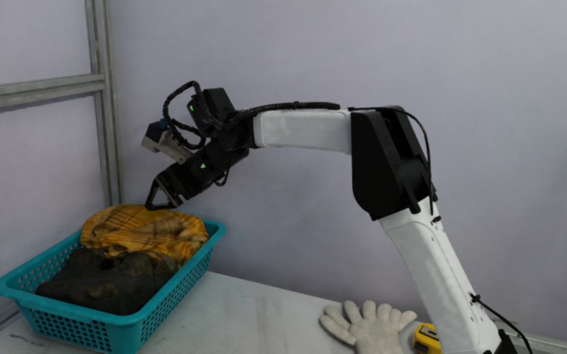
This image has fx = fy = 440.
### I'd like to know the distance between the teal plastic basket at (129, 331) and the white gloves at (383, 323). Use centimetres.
42.1

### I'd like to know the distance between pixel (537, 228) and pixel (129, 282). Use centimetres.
68.2

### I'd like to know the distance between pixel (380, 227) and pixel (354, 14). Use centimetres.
39.0

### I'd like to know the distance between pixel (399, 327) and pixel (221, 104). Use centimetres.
49.6

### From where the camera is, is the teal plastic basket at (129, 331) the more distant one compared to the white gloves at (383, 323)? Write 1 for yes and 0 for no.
0

